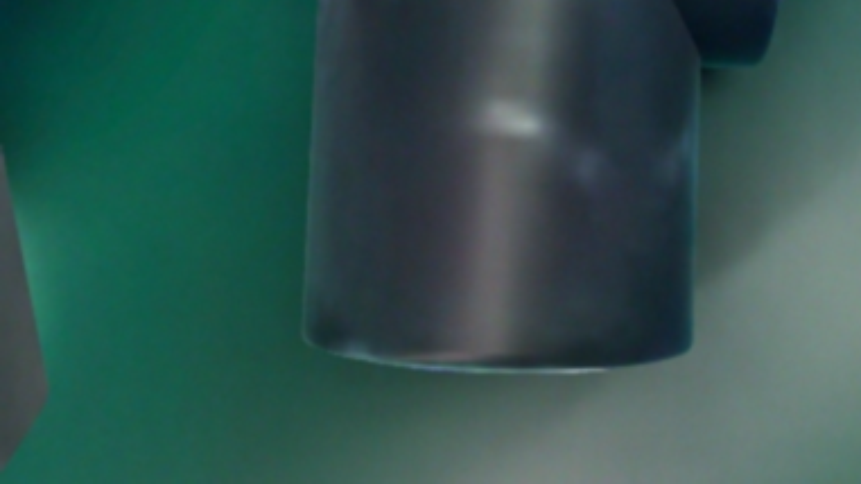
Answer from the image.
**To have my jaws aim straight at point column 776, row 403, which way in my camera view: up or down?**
Shift down.

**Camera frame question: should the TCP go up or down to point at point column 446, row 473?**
Down in the wrist-cam view.

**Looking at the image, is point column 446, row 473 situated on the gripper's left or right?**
From what I can see, left.

